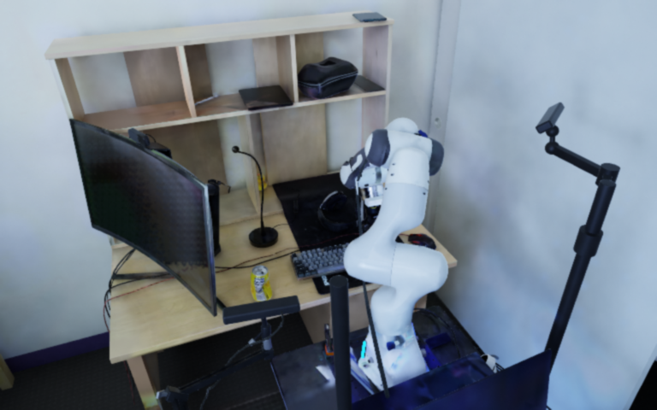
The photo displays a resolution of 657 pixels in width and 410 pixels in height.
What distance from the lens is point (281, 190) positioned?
7.185ft

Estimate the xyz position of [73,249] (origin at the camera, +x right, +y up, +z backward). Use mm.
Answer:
(-1144, -202, -2100)

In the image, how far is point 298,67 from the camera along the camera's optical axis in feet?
6.604

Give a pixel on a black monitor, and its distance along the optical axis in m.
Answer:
[150, 222], 1.527 m

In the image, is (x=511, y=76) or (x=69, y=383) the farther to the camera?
(x=69, y=383)

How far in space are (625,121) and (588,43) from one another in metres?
0.266

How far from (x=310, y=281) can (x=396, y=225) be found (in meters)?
0.631

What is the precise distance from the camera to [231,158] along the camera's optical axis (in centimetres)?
215.8

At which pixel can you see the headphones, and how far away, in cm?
(330, 204), 199.0 cm

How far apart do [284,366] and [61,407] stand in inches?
54.39

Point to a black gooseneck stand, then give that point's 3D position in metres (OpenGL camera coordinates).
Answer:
(257, 238), at (-0.286, -0.135, -1.869)

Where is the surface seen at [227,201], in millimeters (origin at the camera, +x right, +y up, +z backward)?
(-463, 18, -2132)

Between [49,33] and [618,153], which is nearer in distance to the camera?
[618,153]

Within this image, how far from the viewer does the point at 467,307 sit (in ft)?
7.806

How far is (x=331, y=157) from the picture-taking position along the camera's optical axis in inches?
92.56

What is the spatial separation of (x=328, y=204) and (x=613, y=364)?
1.177 m

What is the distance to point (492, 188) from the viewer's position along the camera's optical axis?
78.41 inches

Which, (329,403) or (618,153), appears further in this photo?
(618,153)

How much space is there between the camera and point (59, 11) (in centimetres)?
164.9

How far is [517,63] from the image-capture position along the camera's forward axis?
1.702 meters
